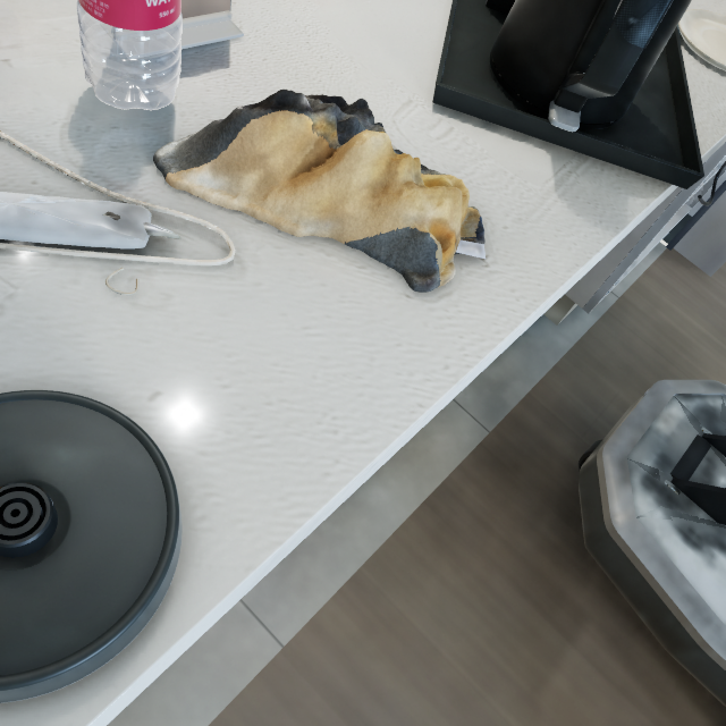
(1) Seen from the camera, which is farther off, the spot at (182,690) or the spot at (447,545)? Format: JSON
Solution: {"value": "spot at (447,545)"}
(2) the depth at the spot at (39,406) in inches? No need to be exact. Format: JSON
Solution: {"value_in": 12}
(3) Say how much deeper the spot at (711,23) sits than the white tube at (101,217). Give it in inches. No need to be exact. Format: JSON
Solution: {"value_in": 15}
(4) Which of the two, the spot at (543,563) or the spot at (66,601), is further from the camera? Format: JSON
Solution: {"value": "spot at (543,563)"}
